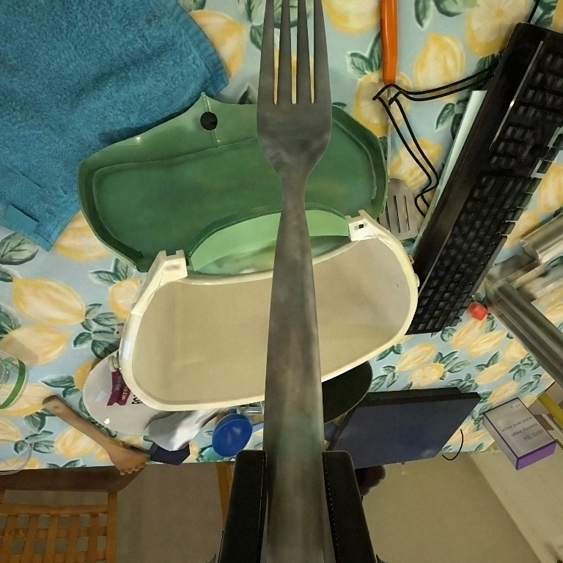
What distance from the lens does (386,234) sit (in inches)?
12.18

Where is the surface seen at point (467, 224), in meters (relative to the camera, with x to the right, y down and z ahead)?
(0.266, -0.081, 0.600)

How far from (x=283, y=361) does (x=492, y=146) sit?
20.95 inches

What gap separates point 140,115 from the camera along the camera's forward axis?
1.402 ft

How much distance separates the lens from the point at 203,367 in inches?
17.27

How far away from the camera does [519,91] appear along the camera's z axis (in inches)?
19.41

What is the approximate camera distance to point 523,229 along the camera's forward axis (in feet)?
2.259

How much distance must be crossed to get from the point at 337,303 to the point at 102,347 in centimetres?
34.4

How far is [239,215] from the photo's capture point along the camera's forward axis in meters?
0.273

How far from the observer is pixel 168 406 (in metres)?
0.397

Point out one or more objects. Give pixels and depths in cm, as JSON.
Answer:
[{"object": "black keyboard", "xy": [476, 207], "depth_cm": 58.5}, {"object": "kitchen utensil", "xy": [399, 190], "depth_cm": 56.4}, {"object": "silver fork", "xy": [286, 401], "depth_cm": 10.6}, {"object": "laptop", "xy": [402, 429], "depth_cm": 90.9}]

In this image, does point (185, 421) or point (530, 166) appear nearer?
point (530, 166)

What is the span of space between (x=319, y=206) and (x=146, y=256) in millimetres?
128

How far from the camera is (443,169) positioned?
0.573m

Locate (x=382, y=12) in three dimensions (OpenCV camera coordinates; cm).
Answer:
(10.3, -27.4, 42.8)

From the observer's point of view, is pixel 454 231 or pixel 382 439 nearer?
pixel 454 231

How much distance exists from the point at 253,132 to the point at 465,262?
39.6cm

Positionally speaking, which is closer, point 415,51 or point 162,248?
point 162,248
